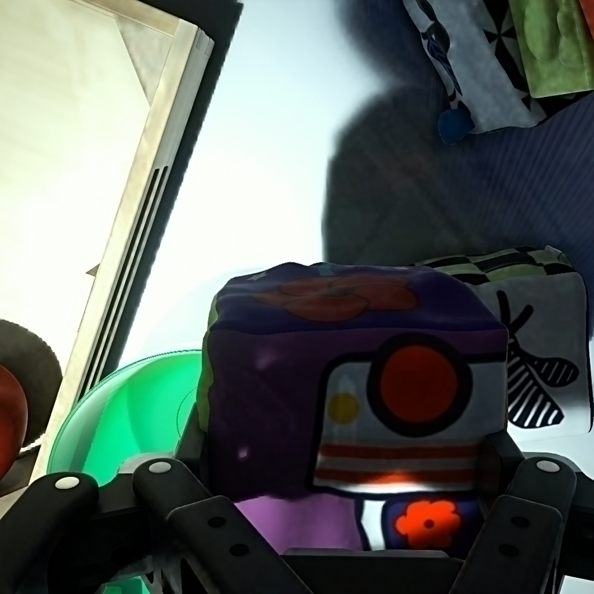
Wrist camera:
Q: Less than 7 centimetres from the camera: is that where the spot at pixel [443, 417] is?
A: no
Q: Okay, the spot at pixel [241, 94] versus the spot at pixel [350, 409]: which one's closer to the camera?
A: The spot at pixel [350, 409] sits closer.
Q: How far does the spot at pixel [151, 267] lie from the point of view of this shot in centimeters? No need to be exact.
A: About 35 centimetres.
